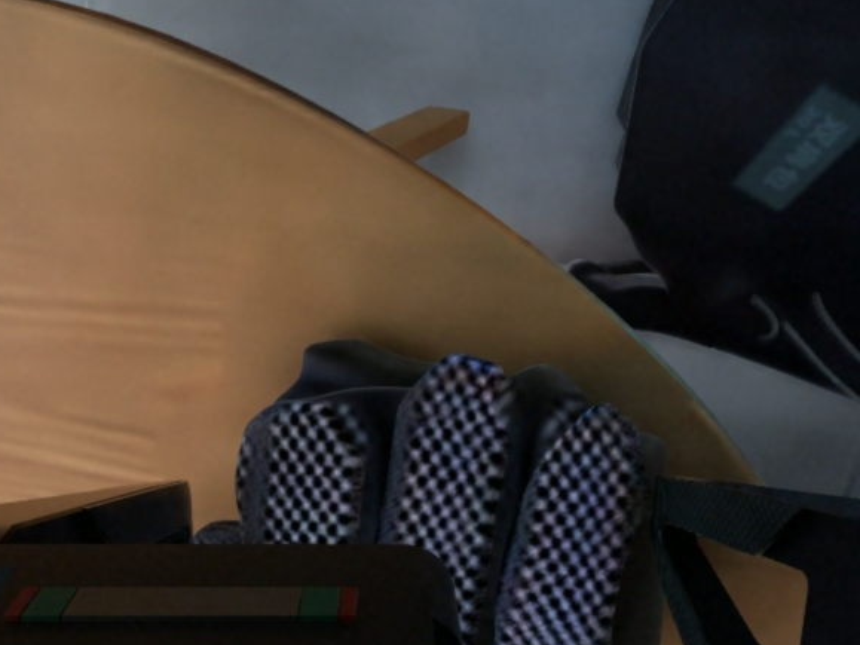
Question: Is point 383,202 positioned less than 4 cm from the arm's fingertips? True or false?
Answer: False

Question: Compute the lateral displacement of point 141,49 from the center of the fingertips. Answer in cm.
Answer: 5.9 cm left, approximately.

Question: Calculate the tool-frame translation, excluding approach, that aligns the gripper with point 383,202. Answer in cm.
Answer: It's 0.9 cm left and 6.2 cm up in the gripper's frame.

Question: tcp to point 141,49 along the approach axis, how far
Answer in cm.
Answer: Around 2.3 cm forward.

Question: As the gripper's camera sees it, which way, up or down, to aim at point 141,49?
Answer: Up.

